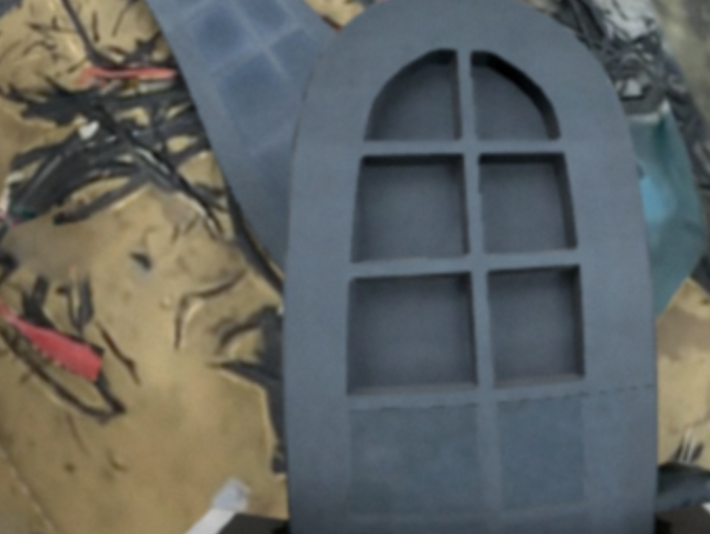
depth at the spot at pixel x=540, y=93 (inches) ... 3.4
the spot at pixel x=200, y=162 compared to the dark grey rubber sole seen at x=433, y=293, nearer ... dark grey rubber sole seen at x=433, y=293
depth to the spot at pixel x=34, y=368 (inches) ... 8.6
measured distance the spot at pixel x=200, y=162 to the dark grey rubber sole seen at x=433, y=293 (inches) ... 6.5
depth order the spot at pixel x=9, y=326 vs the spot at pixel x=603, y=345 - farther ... spot at pixel x=9, y=326
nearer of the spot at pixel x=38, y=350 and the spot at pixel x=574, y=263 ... spot at pixel x=574, y=263
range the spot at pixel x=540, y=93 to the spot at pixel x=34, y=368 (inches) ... 9.3
